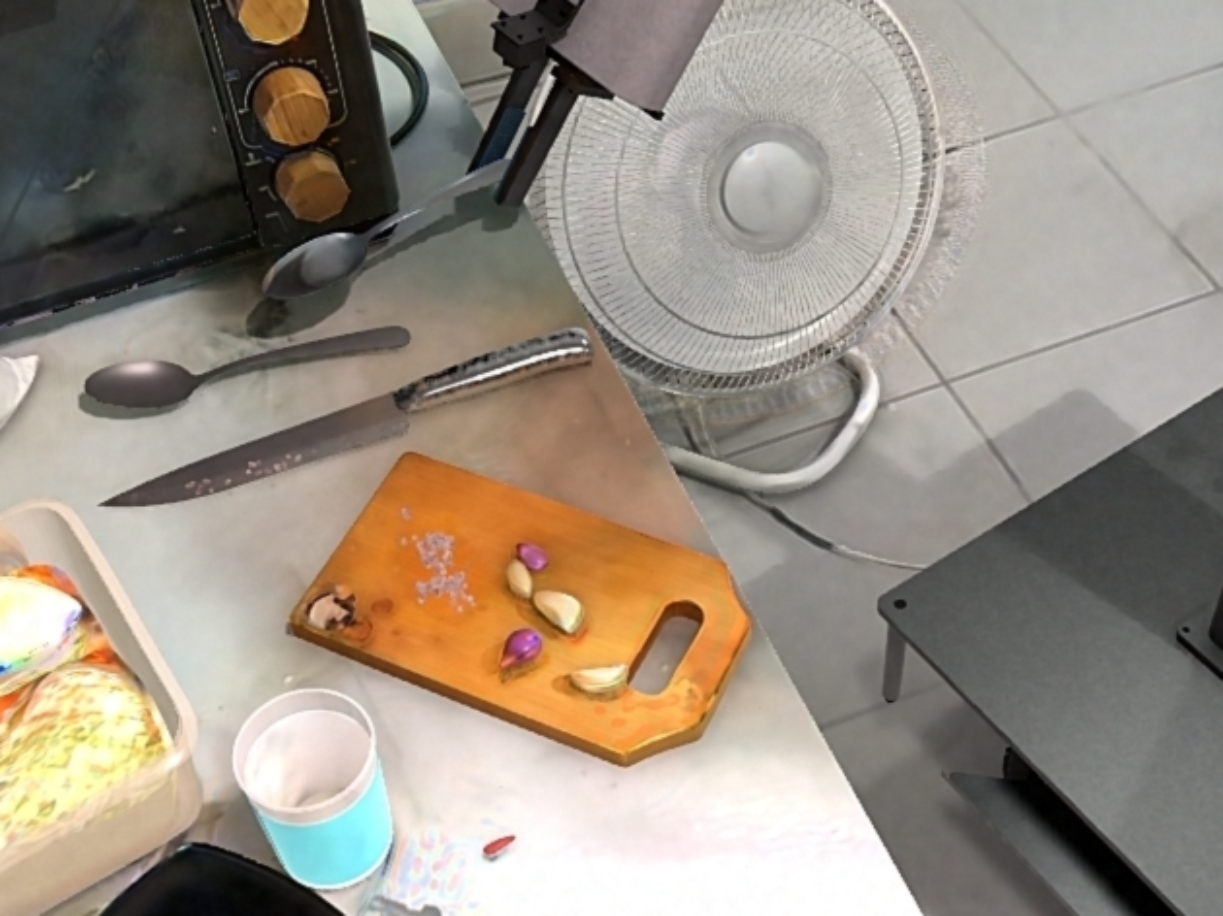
Roughly how long would you say the turquoise white cup is? Give it in inches. Leave out the unit.
4.0

The turquoise white cup or the grey spoon at pixel column 342, row 251, which one's closer?
turquoise white cup

teleop here, will the turquoise white cup fit between the pads at 5 inches open? (Y/N)
Y

